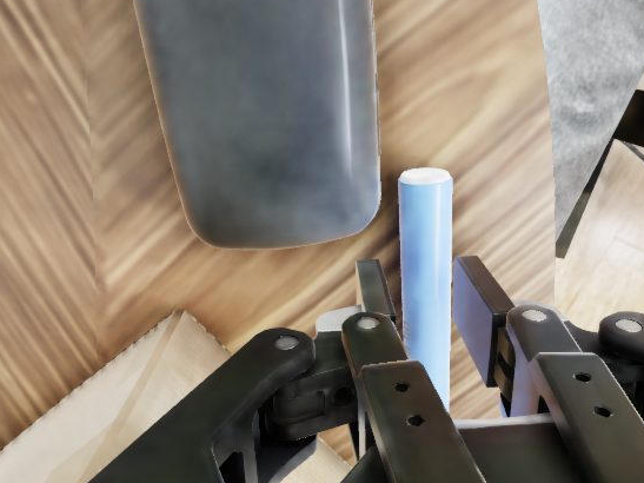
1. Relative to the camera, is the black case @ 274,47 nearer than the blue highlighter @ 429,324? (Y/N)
Y.
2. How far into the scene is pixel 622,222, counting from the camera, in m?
1.211 meters.
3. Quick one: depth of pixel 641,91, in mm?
It's about 858 millimeters away.
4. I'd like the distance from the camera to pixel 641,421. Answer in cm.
Approximately 8.7 centimeters.
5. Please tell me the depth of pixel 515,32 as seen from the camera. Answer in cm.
I'd say 17.9 centimeters.
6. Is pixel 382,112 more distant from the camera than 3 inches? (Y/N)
Y.
